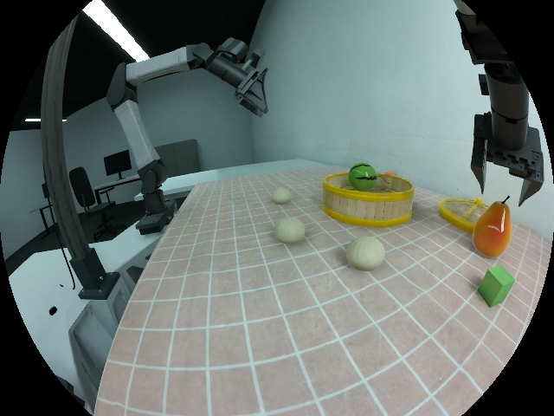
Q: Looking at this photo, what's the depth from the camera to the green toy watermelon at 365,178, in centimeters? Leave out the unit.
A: 40.8
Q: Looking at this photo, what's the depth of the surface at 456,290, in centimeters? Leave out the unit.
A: 14.3
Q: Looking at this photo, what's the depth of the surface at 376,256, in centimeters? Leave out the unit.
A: 20.6
